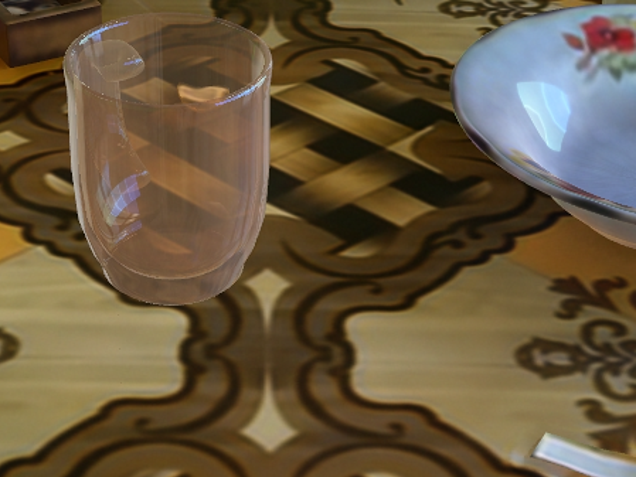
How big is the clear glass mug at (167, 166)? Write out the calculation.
Actual span ≈ 11.2 cm
Edge pixels: (167, 13), (167, 305)
Apparent span = 305 - 13 = 292 px
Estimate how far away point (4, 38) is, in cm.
68.7
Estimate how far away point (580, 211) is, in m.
0.556
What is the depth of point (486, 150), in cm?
54.2
